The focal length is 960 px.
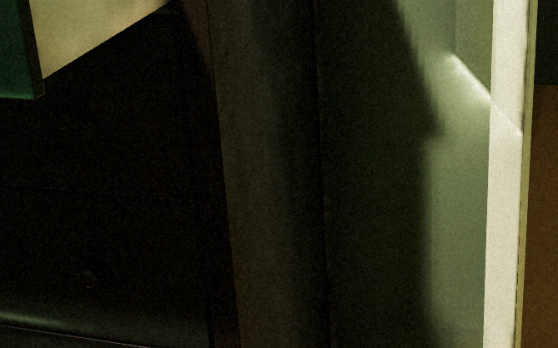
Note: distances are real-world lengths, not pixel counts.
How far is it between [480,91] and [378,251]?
322 millimetres

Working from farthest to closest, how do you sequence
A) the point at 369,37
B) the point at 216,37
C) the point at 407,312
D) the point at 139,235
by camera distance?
the point at 407,312, the point at 369,37, the point at 139,235, the point at 216,37

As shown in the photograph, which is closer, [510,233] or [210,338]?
[210,338]

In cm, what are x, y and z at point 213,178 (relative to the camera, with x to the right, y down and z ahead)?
(-7.5, 0.5, 108.1)

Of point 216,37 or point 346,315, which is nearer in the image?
point 216,37

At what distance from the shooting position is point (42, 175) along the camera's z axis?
1162 millimetres

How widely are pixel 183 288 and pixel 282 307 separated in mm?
219

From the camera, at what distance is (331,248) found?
1544 mm

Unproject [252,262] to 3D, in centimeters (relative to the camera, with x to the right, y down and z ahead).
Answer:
(-3.4, 11.2, 120.7)

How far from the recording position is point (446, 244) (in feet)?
4.983

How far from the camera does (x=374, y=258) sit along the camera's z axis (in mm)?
1572

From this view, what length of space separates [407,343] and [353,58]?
505 mm

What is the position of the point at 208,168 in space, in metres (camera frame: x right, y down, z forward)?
(-0.080, -0.006, 1.078)

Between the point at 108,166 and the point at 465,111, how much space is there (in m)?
0.566

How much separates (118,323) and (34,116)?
0.290 metres

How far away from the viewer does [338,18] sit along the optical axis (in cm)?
142.2

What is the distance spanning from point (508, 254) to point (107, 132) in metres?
0.690

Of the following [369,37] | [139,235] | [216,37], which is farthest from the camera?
[369,37]

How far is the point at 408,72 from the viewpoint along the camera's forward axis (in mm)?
1422

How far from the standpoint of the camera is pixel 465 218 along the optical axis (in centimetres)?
149.0

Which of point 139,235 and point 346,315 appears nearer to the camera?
point 139,235

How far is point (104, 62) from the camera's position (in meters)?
1.067

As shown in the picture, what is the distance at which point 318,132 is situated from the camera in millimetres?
1431
